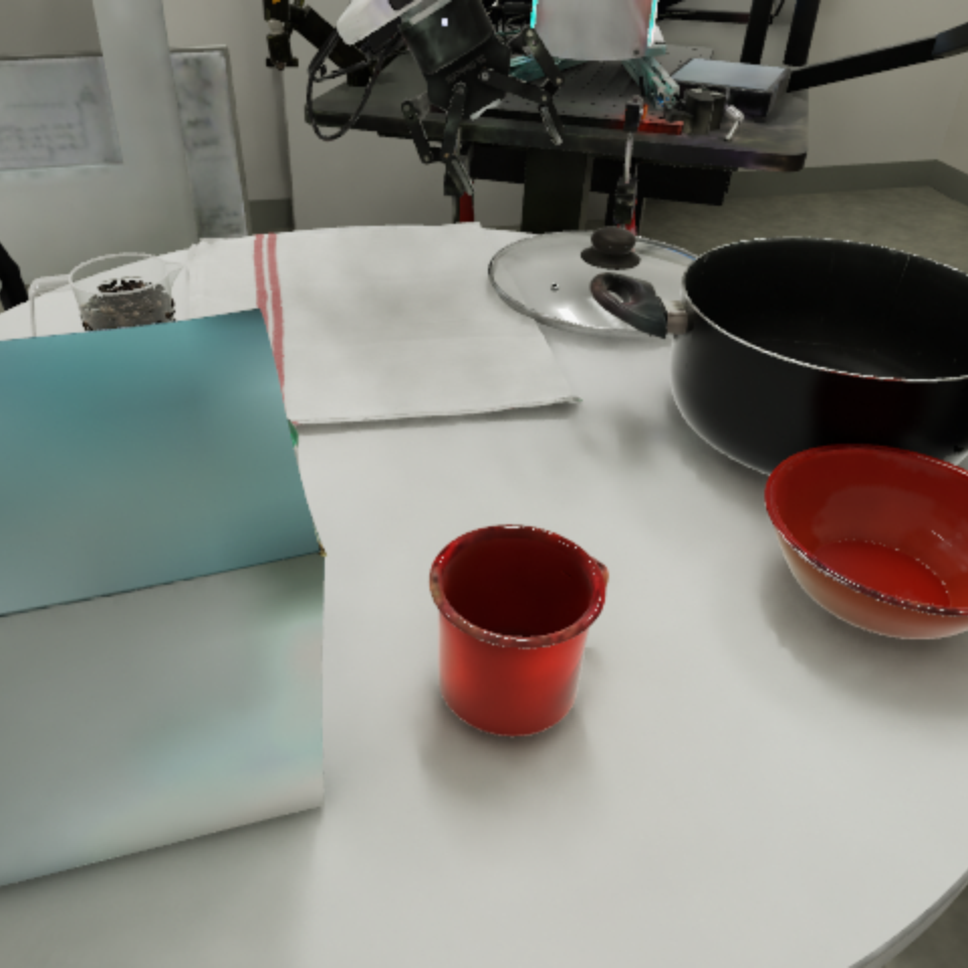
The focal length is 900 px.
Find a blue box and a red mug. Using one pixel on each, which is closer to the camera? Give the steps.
Blue box: pixel (51, 650), depth ~ 34.1 cm
Red mug: pixel (521, 658), depth ~ 44.1 cm
Compare the depths: 34.1 < 44.1
Closer to the camera: blue box
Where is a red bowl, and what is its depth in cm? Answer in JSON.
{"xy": [898, 507], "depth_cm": 60.8}
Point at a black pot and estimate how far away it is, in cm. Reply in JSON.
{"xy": [858, 357], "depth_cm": 79.6}
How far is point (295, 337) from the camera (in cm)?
83.0
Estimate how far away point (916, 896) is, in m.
0.414
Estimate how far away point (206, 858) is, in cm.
42.6
